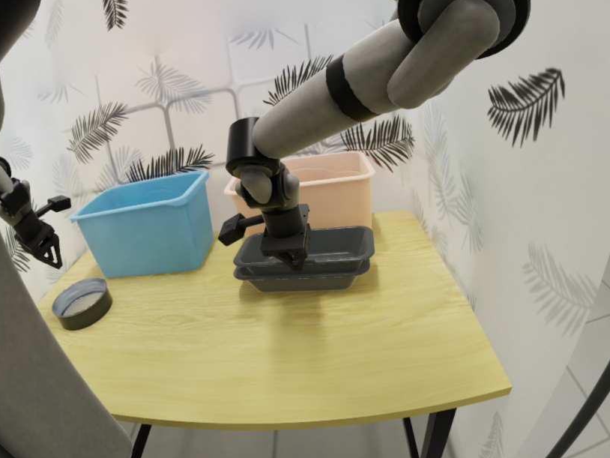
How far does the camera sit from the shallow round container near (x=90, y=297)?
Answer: About 705 mm
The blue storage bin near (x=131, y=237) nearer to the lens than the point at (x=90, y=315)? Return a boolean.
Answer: False
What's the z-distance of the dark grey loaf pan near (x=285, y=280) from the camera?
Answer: About 620 mm
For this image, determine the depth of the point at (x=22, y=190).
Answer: About 469 mm
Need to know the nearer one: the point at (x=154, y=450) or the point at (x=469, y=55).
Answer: The point at (x=469, y=55)
